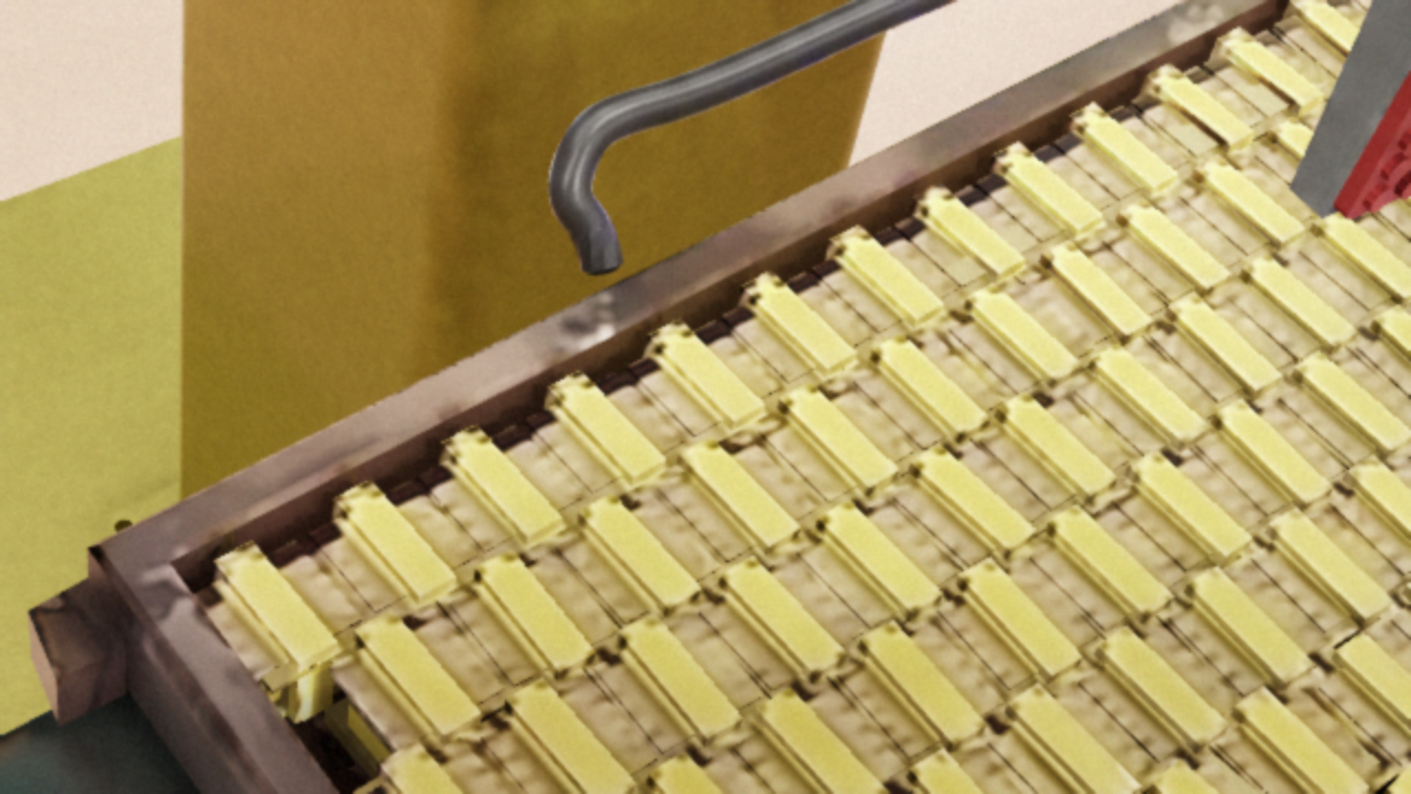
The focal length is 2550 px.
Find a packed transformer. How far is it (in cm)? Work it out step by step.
Pixel: (1211, 120)
Edge pixels: (1149, 74), (1239, 149)
Size in pixels = sqrt((1239 - 1149)**2 + (149 - 74)**2) = 117 px
Real size ~ 1.8 cm
Distance = focal length * real size / size in pixels = 2550 * 1.8 / 117 = 39.2 cm
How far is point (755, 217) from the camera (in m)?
0.351
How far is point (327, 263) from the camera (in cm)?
67.3
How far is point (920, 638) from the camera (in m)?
0.311
